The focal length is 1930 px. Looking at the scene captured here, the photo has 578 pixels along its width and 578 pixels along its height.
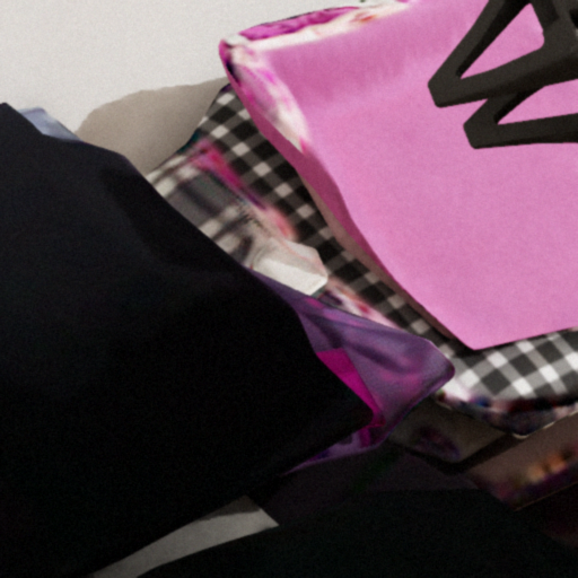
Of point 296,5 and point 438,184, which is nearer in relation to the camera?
point 438,184

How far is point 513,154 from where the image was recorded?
3.472 feet

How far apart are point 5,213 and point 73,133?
15.9 centimetres

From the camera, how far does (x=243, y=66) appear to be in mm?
1028

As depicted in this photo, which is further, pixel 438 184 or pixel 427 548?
pixel 438 184

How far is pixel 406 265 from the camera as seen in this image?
997 millimetres

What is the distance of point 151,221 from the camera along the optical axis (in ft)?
3.012

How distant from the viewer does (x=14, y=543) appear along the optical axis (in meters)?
0.758

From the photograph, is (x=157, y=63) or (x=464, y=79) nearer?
(x=464, y=79)

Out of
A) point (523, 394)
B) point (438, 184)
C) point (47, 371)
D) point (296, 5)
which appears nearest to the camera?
point (47, 371)

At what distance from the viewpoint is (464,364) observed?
0.977 meters

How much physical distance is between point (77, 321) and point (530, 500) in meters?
0.285

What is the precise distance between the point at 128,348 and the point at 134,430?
0.143 ft

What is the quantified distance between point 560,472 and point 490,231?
5.19 inches

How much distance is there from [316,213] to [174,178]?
0.084 meters

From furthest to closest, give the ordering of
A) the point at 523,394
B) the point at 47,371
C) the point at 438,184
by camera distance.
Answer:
the point at 438,184 > the point at 523,394 > the point at 47,371

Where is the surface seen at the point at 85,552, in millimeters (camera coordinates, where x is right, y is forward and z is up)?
(-82, 773, -106)

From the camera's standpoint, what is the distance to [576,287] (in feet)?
3.326

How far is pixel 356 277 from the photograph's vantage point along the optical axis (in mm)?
1007

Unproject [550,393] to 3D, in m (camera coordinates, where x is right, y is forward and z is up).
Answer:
(0.132, 0.975, -0.053)

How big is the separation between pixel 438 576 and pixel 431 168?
0.297 metres

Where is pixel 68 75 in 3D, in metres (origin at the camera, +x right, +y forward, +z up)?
(-0.120, 1.053, 0.117)

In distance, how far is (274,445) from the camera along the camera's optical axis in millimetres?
843
